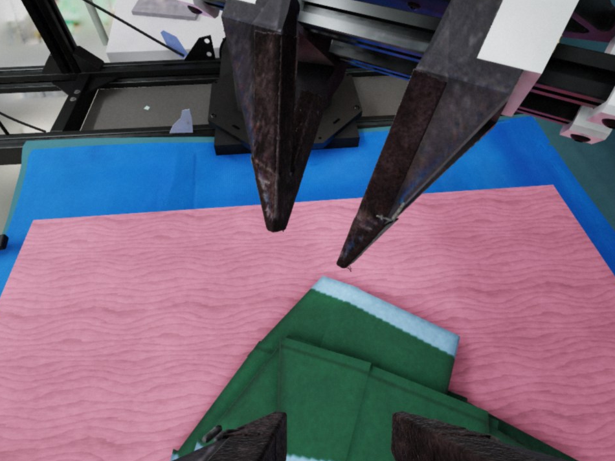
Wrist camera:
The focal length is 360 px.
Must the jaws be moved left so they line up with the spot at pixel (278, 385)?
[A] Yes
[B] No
A
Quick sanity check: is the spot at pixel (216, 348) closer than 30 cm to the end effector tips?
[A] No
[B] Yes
B
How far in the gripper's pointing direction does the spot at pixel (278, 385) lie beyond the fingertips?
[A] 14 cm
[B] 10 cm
B
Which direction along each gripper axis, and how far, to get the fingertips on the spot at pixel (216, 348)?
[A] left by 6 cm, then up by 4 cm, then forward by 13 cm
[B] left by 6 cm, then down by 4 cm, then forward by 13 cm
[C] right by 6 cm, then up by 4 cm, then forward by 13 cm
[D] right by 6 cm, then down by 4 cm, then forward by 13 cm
B
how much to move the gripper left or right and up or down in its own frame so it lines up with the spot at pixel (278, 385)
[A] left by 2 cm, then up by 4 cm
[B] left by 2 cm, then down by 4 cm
B
